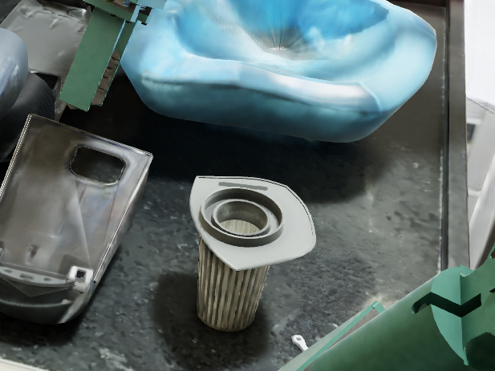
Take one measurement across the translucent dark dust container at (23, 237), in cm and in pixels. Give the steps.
Real span ~ 15.8 cm
Edge pixels: (23, 319), (93, 134)
Span in the image = sqrt((93 - 23)**2 + (319 - 134)**2) = 198 px
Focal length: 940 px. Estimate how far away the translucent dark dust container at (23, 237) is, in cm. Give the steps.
Depth = focal length * real span / span in the image = 940 * 15.8 / 198 = 75.0 cm
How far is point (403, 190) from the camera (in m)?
0.881
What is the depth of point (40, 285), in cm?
66.7
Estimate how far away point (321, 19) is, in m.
0.932
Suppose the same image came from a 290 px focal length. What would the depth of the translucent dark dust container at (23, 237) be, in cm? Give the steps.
Depth = focal length * real span / span in the image = 290 * 15.8 / 198 = 23.1 cm
